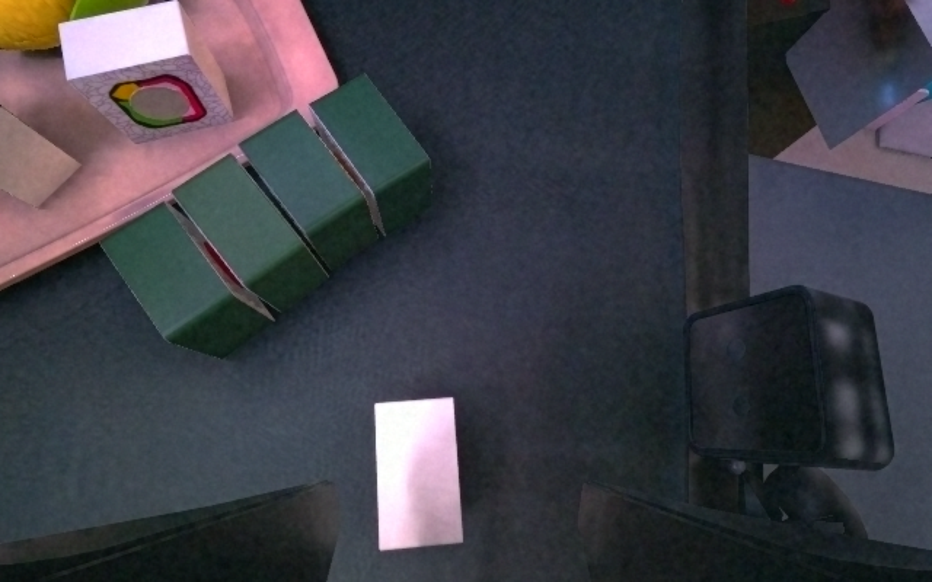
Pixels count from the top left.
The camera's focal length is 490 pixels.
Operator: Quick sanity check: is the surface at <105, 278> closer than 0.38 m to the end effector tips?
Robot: yes
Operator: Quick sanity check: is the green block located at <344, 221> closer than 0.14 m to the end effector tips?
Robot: yes
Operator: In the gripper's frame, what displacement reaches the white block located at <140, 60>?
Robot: left 0.099 m, up 0.078 m, forward 0.098 m
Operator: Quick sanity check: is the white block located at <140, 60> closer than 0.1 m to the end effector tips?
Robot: no
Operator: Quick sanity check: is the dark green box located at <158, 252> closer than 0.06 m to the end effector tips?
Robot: no
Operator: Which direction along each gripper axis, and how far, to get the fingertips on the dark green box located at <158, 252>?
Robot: left 0.085 m, up 0.029 m, forward 0.060 m
